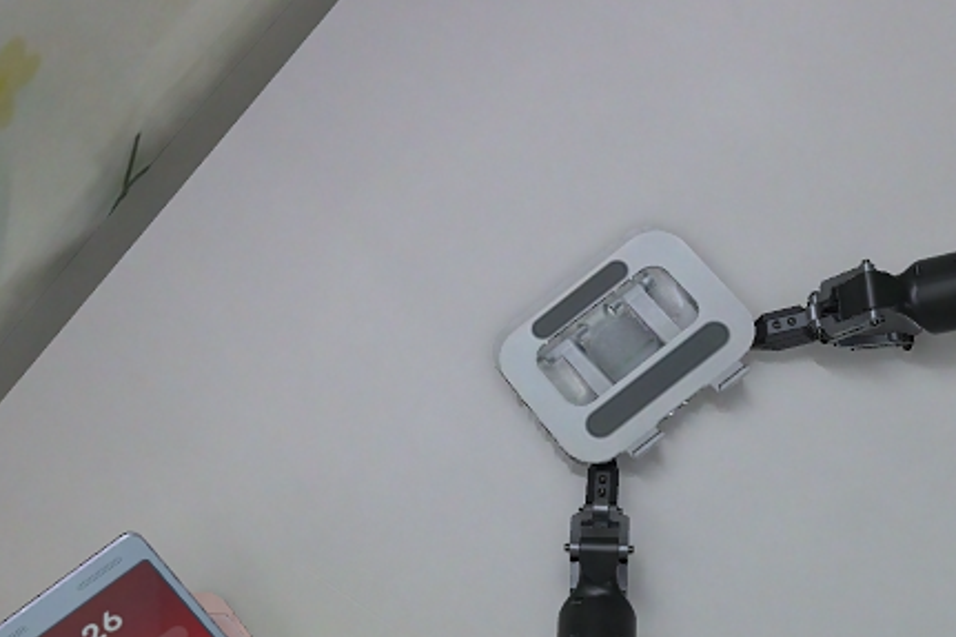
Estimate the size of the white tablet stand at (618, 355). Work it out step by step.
True size ≈ 15.3 cm
Opposite edges: (537, 419), (718, 278)
Size in pixels = √((718 - 537)² + (419 - 278)²) = 229 px
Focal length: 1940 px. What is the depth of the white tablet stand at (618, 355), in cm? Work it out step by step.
Depth = focal length · true size / size in pixels = 1940 · 15.3 / 229 = 129.6 cm
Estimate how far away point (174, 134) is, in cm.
140.2
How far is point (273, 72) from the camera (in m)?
1.476
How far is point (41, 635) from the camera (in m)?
1.141
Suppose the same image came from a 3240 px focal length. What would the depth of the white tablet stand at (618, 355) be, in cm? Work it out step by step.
Depth = focal length · true size / size in pixels = 3240 · 15.3 / 229 = 216.5 cm
